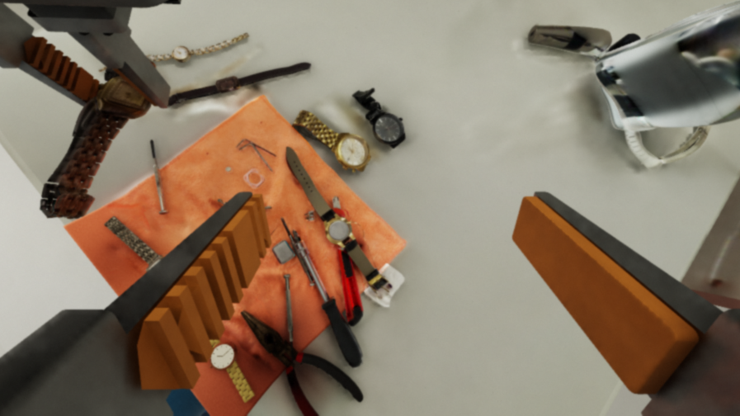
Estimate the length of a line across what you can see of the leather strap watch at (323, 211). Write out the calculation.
True size ~ 19.7 cm
Edges: (287, 166), (384, 285)
Size in the image = sqrt((384 - 287)**2 + (285 - 166)**2) = 154 px
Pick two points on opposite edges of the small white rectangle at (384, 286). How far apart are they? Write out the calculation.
True size ~ 4.6 cm
Edges: (374, 301), (397, 270)
Size in the image = sqrt((397 - 374)**2 + (301 - 270)**2) = 39 px
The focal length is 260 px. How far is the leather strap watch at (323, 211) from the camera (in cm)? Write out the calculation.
Distance from the camera = focal length * true size / size in the image = 260 * 19.7 / 154 = 33.3 cm
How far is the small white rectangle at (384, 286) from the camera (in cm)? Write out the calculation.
Distance from the camera = focal length * true size / size in the image = 260 * 4.6 / 39 = 30.7 cm
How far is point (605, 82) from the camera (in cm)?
39.1
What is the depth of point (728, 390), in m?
0.031
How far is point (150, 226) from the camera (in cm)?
30.8
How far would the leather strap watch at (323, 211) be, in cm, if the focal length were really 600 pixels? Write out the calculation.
Distance from the camera = focal length * true size / size in the image = 600 * 19.7 / 154 = 76.8 cm
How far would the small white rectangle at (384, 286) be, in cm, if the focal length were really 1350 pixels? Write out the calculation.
Distance from the camera = focal length * true size / size in the image = 1350 * 4.6 / 39 = 159.2 cm
